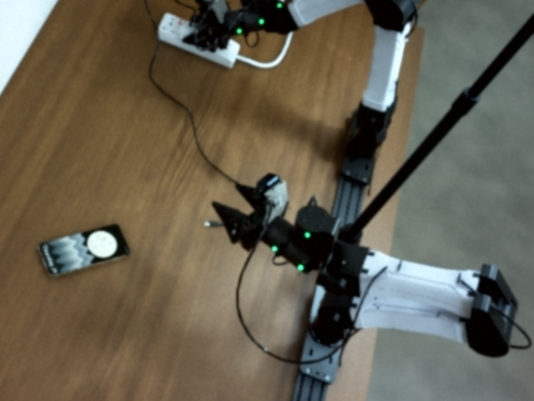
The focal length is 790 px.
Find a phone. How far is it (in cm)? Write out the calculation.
Position in the image: (69, 249)
Edges: (42, 261), (125, 238)
Apparent span = √((125 − 42)² + (261 − 238)²) = 86 px
True span ≈ 16.6 cm
Distance = focal length × true span / apparent span = 790 × 16.6 / 86 = 152.5 cm
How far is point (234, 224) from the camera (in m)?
1.40
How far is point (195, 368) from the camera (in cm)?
143.0
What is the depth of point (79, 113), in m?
1.67
